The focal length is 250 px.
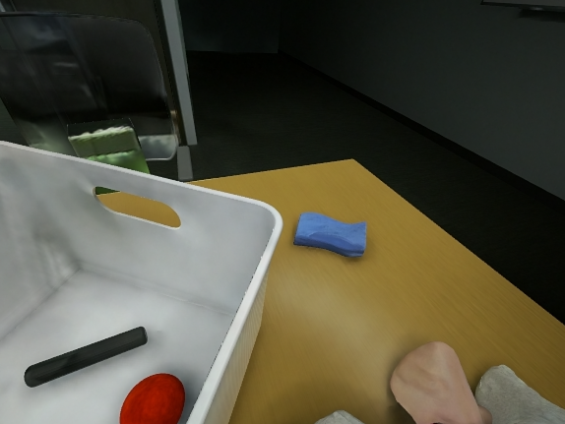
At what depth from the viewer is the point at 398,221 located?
1.501 feet

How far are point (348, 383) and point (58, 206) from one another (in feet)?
1.14

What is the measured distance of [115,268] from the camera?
0.982 ft

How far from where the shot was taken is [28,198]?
256 millimetres

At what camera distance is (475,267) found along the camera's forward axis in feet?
1.26

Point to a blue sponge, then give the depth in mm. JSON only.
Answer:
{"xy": [316, 223], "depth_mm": 404}

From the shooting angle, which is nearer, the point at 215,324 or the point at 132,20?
the point at 215,324

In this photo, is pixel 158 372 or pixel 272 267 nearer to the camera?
pixel 158 372

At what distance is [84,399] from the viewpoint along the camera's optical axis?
8.12 inches

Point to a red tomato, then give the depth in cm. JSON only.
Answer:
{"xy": [146, 400], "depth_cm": 17.4}

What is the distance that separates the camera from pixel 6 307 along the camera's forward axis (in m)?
0.24

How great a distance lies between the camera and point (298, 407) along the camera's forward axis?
0.22m

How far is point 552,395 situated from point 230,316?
0.35 meters

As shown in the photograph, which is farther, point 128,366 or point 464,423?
point 128,366

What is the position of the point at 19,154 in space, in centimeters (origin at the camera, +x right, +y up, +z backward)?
(-23.3, 4.7, -22.7)

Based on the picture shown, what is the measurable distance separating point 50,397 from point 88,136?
0.71 m

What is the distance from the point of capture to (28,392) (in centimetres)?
20.7

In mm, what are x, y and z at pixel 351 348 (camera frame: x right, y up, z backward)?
(79, -156, -266)

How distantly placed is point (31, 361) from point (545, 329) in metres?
0.58
